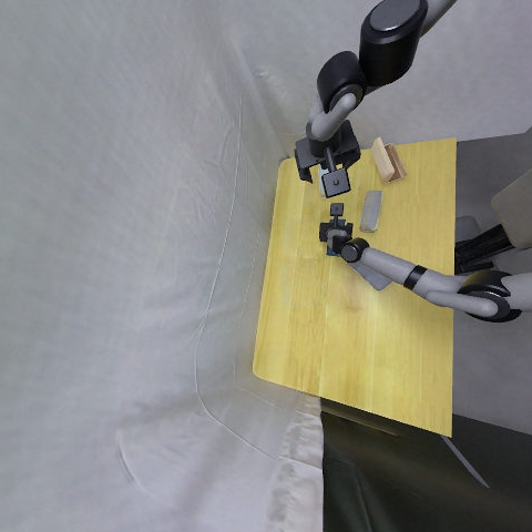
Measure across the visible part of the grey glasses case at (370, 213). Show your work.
Real span ≈ 16.5 cm
Opposite edges: (367, 232), (375, 190)
Apparent span = √((375 − 367)² + (232 − 190)²) = 43 px
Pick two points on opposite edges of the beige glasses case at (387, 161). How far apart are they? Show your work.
Real span ≈ 18.1 cm
Opposite edges: (377, 137), (396, 181)
Apparent span = √((396 − 377)² + (181 − 137)²) = 48 px
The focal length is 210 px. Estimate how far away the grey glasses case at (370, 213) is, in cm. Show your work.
Depth = focal length × real span / apparent span = 210 × 16.5 / 43 = 80.6 cm
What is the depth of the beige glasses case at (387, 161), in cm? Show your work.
Depth = focal length × real span / apparent span = 210 × 18.1 / 48 = 79.2 cm
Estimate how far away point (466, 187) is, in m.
1.333
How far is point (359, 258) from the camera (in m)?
0.590
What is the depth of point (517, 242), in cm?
57.1
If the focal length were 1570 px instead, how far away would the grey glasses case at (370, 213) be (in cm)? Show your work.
Depth = focal length × real span / apparent span = 1570 × 16.5 / 43 = 602.4 cm
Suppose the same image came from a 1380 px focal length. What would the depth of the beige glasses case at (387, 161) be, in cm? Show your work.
Depth = focal length × real span / apparent span = 1380 × 18.1 / 48 = 520.4 cm
